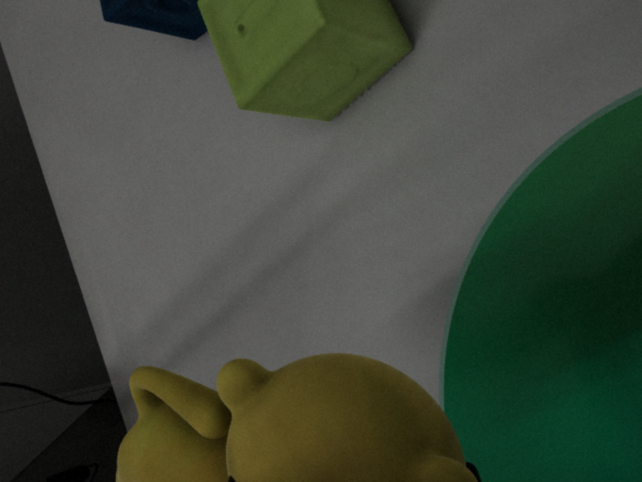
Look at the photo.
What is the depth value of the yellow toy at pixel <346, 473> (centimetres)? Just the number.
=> 10.9
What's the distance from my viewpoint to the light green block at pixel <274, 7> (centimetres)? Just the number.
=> 24.4
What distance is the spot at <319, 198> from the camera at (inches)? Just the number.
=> 12.1
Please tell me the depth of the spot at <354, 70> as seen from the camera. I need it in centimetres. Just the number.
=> 26.4
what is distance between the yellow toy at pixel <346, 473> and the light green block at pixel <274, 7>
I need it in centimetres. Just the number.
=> 18.5
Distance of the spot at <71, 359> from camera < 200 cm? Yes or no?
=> Yes
